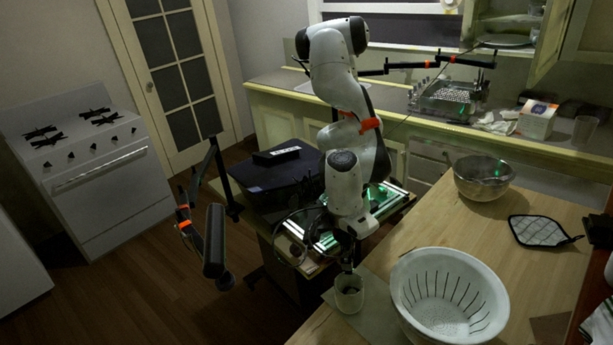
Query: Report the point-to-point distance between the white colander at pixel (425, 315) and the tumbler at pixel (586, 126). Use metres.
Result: About 1.23 m
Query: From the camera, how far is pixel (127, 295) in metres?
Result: About 2.27 m
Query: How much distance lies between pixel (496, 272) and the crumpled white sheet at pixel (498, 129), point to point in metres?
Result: About 0.98 m
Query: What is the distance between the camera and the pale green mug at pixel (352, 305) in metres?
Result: About 0.92 m
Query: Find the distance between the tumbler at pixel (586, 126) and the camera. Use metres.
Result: About 1.50 m
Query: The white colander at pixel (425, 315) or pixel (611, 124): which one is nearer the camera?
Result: The white colander at pixel (425, 315)
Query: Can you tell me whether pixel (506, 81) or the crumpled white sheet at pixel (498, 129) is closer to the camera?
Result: The crumpled white sheet at pixel (498, 129)
